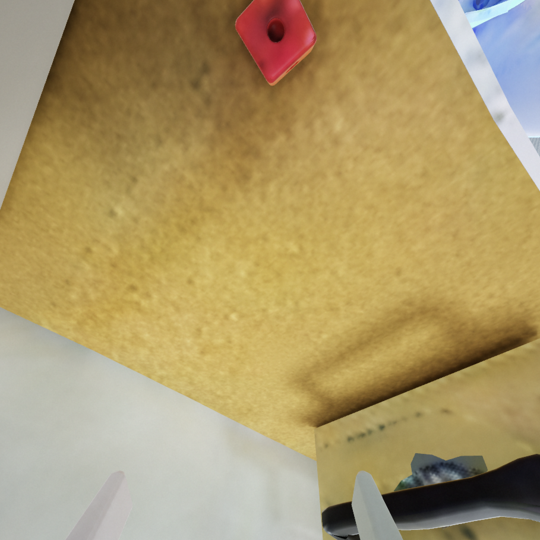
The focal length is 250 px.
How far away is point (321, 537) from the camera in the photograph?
402mm

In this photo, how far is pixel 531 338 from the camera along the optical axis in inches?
11.67

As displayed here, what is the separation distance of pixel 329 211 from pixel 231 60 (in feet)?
0.42

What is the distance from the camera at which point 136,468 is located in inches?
11.61

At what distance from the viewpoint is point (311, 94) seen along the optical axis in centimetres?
17.9

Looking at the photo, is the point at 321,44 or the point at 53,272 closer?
the point at 321,44

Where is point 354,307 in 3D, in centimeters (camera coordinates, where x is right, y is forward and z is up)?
(9.3, 28.2, -4.2)

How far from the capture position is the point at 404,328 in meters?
0.30

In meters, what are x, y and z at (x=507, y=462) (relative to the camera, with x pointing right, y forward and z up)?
(0.225, 0.241, -0.183)

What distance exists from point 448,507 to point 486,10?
1.433 feet

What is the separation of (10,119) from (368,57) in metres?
0.24

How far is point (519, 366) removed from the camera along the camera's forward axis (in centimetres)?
27.6

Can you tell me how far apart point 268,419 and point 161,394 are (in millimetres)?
178

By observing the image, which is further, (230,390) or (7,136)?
(230,390)

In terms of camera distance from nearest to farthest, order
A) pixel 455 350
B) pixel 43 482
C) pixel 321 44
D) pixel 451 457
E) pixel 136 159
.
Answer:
1. pixel 321 44
2. pixel 136 159
3. pixel 43 482
4. pixel 451 457
5. pixel 455 350

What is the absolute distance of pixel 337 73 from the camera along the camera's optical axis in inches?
6.77

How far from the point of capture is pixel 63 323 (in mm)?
316

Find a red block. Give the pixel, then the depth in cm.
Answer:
(283,30), 13.9 cm
